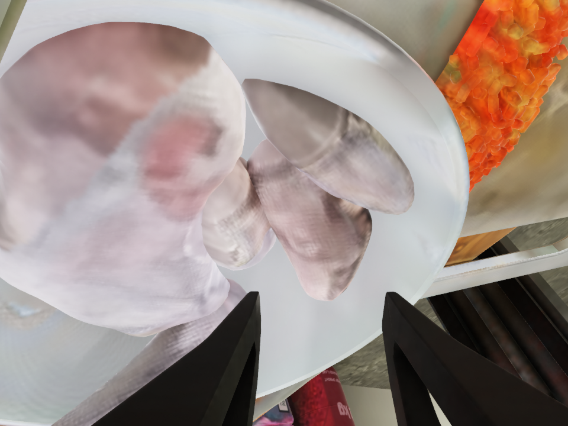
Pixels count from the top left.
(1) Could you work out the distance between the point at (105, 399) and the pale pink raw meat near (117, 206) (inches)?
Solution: 3.1
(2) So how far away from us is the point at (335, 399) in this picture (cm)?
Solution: 180.2
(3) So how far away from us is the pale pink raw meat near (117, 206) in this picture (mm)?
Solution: 99
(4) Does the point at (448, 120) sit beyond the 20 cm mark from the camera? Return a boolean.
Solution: false
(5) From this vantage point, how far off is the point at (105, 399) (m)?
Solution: 0.138
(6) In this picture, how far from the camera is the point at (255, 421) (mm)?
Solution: 1472
